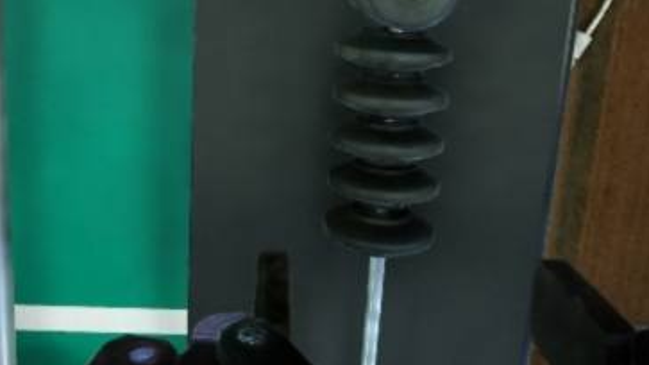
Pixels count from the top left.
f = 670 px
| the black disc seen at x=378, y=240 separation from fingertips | 13mm |
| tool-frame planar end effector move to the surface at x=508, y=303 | 44mm right and 30mm down |
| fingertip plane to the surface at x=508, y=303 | 44mm |
